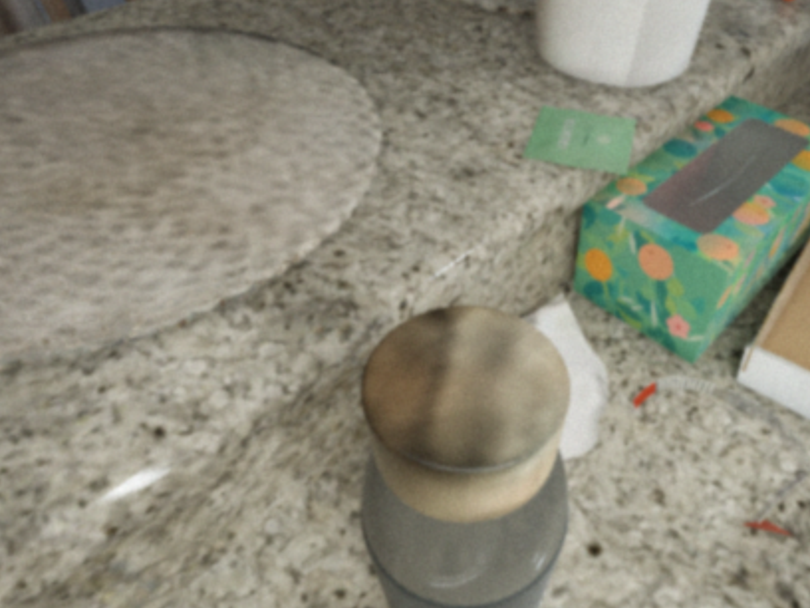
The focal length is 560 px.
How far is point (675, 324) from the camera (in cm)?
42.3
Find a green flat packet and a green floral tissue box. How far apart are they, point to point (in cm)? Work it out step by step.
Green flat packet: at (606, 138), depth ~ 41.0 cm
Green floral tissue box: at (717, 219), depth ~ 40.0 cm
Offset in the image plane ~ 10.0 cm
Depth offset = 41.0 - 40.0 = 1.0 cm
Distance = sqrt(offset in the image plane**2 + depth offset**2) = sqrt(10.0**2 + 1.0**2) = 10.0 cm
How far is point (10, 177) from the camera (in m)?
0.36
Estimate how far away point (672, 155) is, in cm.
44.8
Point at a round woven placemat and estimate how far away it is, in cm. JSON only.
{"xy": [86, 217], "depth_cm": 33.8}
